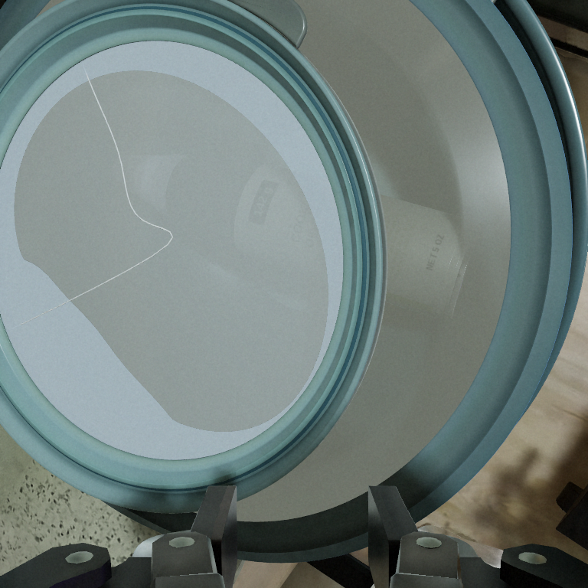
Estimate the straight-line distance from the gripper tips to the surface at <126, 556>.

373 mm

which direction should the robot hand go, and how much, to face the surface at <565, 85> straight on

right: 99 mm; up: 135 mm

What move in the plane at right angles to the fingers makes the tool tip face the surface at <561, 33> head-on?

right: 129 mm; up: 182 mm

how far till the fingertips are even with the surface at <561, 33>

154 mm

